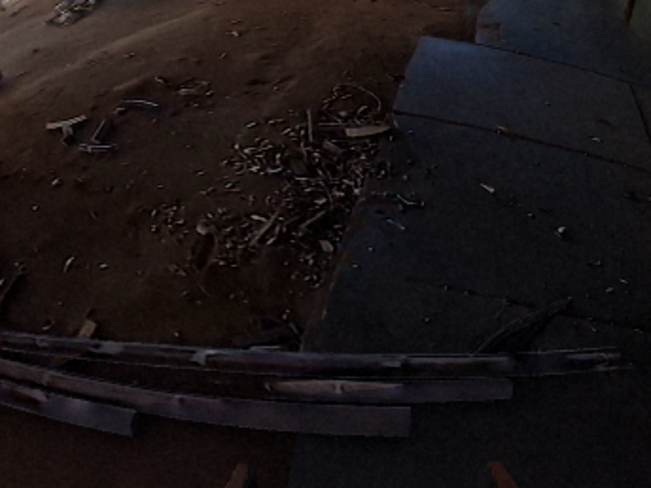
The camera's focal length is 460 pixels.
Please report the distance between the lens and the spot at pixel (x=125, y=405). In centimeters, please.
60.8 centimeters
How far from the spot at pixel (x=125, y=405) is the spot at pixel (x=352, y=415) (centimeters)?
33.8 centimeters
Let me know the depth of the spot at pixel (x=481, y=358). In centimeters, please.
58.2 centimeters
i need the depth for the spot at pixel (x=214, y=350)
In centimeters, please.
63.3 centimeters
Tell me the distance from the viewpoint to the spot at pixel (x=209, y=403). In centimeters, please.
59.5 centimeters
